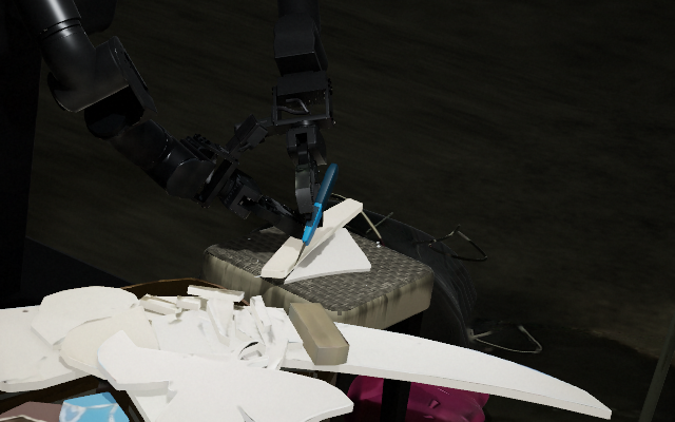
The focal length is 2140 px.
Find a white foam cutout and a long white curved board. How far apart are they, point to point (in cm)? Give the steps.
White foam cutout: at (208, 378), depth ≈ 315.4 cm
Long white curved board: at (402, 363), depth ≈ 339.4 cm
Difference in the image plane ≈ 29.3 cm
Depth difference = 339.4 − 315.4 = 24.0 cm
Total distance = √(difference in the image plane² + depth difference²) = √(29.3² + 24.0²) = 37.9 cm
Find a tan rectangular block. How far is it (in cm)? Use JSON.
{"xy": [301, 314], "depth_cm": 342.8}
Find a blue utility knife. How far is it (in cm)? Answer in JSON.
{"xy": [324, 198], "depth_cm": 366.2}
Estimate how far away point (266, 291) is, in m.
3.639
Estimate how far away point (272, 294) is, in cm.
363.1
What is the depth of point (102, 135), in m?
3.382
